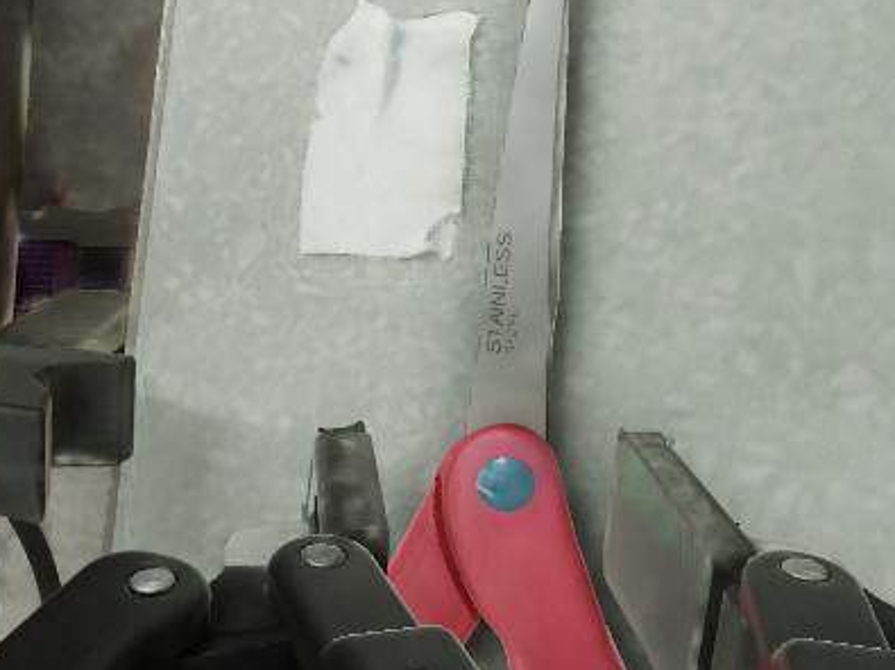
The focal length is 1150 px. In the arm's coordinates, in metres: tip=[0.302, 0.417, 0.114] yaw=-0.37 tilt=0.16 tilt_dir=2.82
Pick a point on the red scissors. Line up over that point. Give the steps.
Red scissors: at (467, 533)
Spot straight below the gripper: (487, 454)
Gap right in the image: about -0.002 m
Gap up in the image: about -0.015 m
Image right, in the arm's axes = (cos(yaw), sin(yaw)) = (cos(-0.37), sin(-0.37)) = (0.932, -0.362)
Image up, in the arm's axes = (-sin(yaw), cos(yaw)) = (0.362, 0.932)
Move = gap right * image right + gap up * image up = -0.002 * (0.932, -0.362) + (-0.015) * (0.362, 0.932) = (-0.007, -0.013) m
New position = tip + move = (0.302, 0.417) + (-0.007, -0.013) = (0.295, 0.404) m
Length of the move = sqrt((-0.007)^2 + (-0.013)^2) = 0.015 m
Lined up before moving (within 0.02 m)? 0.015 < 0.02, so yes
